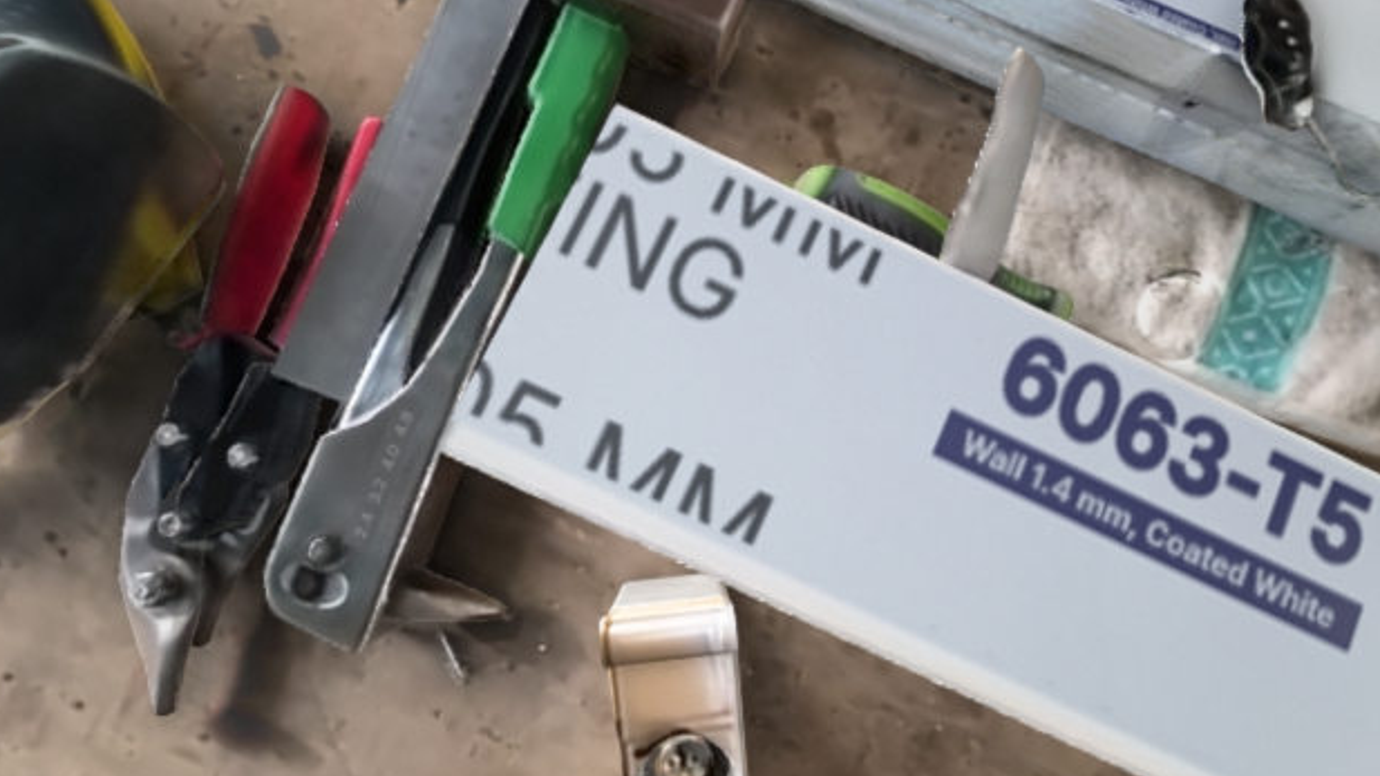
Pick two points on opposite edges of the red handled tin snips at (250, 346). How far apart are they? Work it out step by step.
Actual size ≈ 23.5 cm
Edge pixels: (157, 715), (314, 96)
Size in pixels = √((314 - 157)² + (715 - 96)²) = 639 px
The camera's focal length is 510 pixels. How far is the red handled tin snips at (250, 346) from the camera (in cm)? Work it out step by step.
Distance = focal length · actual size / size in pixels = 510 · 23.5 / 639 = 18.8 cm
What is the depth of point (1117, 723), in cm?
6.6
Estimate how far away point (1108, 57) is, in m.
0.183
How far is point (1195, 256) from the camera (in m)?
0.204
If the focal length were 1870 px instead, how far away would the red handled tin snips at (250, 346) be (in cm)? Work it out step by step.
Distance = focal length · actual size / size in pixels = 1870 · 23.5 / 639 = 68.8 cm
